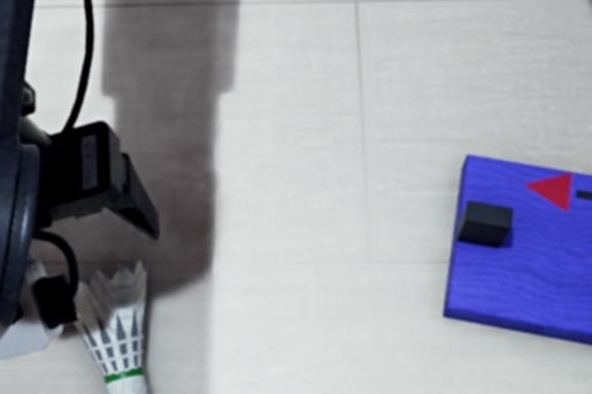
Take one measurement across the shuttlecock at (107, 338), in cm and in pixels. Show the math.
Real span ≈ 4.0 cm
Edge pixels: (81, 338), (143, 338)
Apparent span = 143 - 81 = 62 px
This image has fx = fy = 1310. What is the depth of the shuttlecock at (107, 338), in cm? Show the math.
Depth = focal length × real span / apparent span = 1310 × 4.0 / 62 = 84.5 cm
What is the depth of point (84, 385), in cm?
85.5
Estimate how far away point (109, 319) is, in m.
0.825
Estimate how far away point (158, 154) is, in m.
0.917
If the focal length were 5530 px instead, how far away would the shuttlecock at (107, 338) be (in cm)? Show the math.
Depth = focal length × real span / apparent span = 5530 × 4.0 / 62 = 356.8 cm
